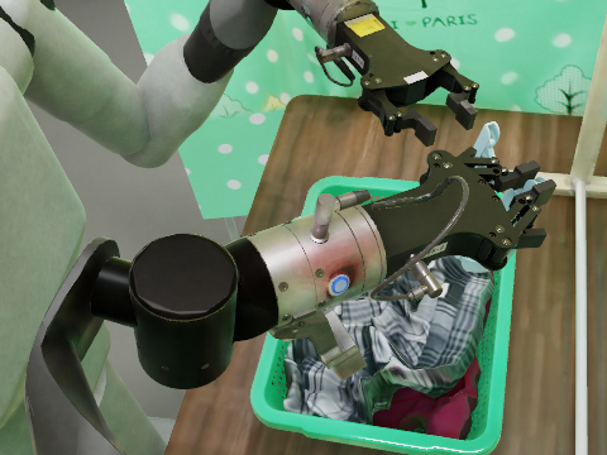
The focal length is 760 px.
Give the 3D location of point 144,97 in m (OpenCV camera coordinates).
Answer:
(-0.186, -0.152, 0.901)

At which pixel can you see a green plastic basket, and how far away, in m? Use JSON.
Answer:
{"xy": [328, 431], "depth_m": 0.790}

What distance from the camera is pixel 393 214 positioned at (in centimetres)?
48.0

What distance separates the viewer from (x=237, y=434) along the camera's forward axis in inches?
36.15

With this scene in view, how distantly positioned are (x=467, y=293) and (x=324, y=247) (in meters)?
0.46

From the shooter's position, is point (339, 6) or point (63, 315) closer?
point (63, 315)

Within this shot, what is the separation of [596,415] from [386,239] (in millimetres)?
548

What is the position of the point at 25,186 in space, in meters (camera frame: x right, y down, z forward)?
(-0.216, -0.032, 0.600)

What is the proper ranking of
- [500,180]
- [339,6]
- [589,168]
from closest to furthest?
[500,180]
[339,6]
[589,168]

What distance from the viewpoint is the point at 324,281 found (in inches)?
17.16

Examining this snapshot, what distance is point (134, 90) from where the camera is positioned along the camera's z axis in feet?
2.89

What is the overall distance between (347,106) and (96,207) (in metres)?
1.15

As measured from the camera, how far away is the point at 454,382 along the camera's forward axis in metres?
0.82

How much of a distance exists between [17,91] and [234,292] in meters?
0.29

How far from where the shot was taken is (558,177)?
1.08 metres

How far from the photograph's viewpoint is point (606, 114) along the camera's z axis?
3.132 feet

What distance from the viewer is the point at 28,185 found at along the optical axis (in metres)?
0.60

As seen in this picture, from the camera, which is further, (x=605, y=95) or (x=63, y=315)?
(x=605, y=95)
